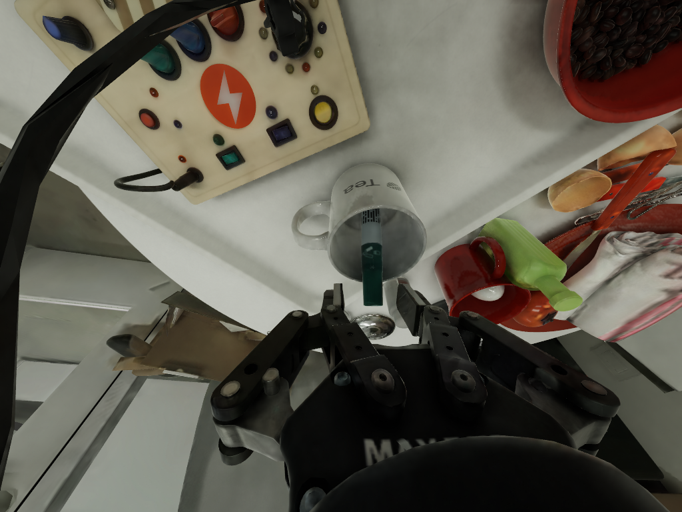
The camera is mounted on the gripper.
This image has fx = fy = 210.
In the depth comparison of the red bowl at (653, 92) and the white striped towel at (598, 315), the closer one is the red bowl.
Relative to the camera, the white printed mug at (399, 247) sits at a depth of 217 millimetres.
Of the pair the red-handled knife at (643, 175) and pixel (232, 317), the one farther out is pixel (232, 317).
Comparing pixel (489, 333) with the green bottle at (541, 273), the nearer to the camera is pixel (489, 333).
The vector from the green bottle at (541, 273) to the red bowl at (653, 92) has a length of 150 millimetres.
